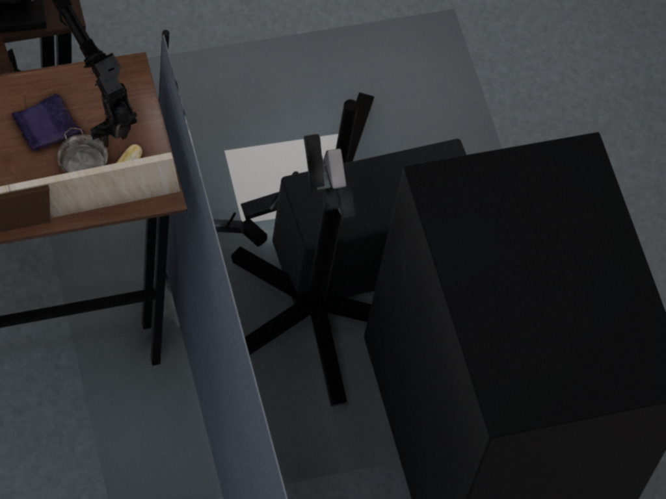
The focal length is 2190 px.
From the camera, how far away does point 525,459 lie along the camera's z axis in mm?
4376

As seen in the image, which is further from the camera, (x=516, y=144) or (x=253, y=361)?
(x=516, y=144)

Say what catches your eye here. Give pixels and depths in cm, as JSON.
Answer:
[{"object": "purple towel", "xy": [56, 119], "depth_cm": 452.5}]

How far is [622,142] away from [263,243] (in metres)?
0.964

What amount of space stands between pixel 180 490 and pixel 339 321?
57.6 centimetres

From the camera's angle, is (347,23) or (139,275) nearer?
(139,275)

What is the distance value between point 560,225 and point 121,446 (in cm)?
118.7

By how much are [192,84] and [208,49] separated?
0.113 metres

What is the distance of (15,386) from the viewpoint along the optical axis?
503.5 centimetres

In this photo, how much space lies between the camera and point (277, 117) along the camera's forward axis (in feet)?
17.920

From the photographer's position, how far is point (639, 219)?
17.776 feet

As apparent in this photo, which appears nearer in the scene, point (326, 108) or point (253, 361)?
point (253, 361)

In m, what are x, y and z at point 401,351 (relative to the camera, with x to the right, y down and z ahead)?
(0.151, 0.226, 4.825)

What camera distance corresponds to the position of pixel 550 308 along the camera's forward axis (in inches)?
172.31

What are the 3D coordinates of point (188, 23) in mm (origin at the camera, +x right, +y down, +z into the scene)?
(-368, -575, 5576)

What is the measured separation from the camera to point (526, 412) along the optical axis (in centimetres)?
425.8

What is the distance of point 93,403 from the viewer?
5.033 m

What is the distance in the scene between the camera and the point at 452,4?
18.649 ft
